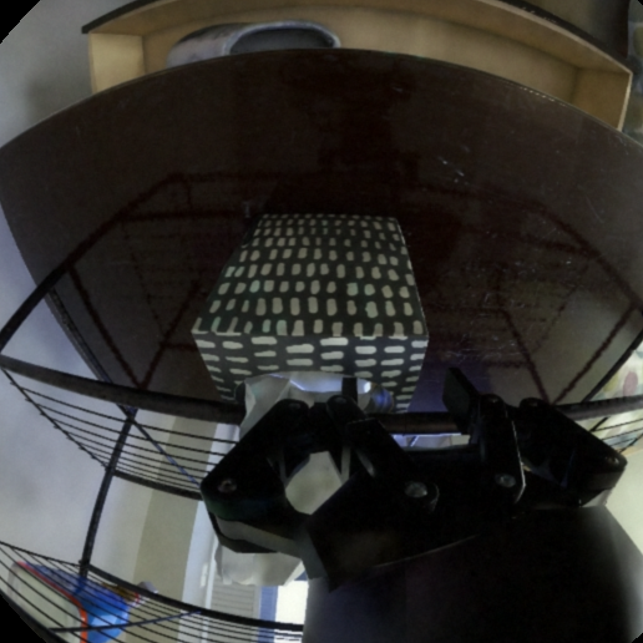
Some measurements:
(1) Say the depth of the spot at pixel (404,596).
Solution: About 2.7 cm
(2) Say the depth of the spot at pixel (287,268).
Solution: About 16.1 cm
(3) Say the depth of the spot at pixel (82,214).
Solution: About 22.4 cm
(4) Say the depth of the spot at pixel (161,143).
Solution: About 18.4 cm
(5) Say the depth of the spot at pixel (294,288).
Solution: About 14.8 cm
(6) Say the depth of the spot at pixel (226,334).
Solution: About 13.2 cm
